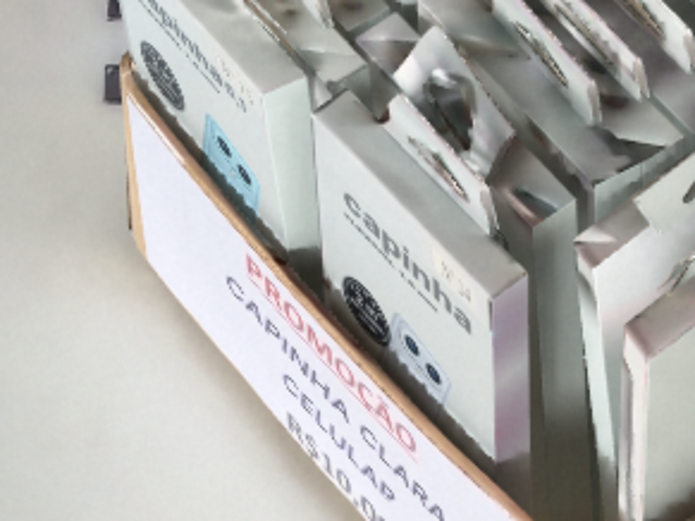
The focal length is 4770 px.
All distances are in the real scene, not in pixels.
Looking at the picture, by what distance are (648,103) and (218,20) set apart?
127 millimetres

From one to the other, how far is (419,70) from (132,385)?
0.689ft

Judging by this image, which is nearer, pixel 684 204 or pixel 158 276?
pixel 684 204

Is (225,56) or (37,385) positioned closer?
(225,56)

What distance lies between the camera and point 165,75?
1.44m

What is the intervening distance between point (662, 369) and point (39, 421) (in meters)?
0.28

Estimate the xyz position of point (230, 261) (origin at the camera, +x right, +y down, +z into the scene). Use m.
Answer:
(-0.036, 0.000, 1.453)

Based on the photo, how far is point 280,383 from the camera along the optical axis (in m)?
1.48

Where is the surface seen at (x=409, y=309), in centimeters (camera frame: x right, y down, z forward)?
(1.8, 1.4, 137.3)

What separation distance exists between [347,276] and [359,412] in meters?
0.05

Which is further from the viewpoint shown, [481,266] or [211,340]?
[211,340]

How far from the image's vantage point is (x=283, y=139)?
138.2cm

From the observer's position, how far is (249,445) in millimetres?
1511

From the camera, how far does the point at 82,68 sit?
5.239 feet

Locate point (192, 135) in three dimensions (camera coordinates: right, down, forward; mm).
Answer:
(-47, -38, 1446)

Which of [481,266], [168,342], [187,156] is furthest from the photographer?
[168,342]

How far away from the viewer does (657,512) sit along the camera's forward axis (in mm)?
1373

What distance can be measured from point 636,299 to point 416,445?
91 millimetres

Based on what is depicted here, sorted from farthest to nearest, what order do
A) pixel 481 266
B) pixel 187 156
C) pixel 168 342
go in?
pixel 168 342, pixel 187 156, pixel 481 266

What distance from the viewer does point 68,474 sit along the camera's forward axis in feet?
4.94

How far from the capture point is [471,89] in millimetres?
1344

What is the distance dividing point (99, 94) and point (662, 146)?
0.985 feet

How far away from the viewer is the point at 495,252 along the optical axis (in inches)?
52.10
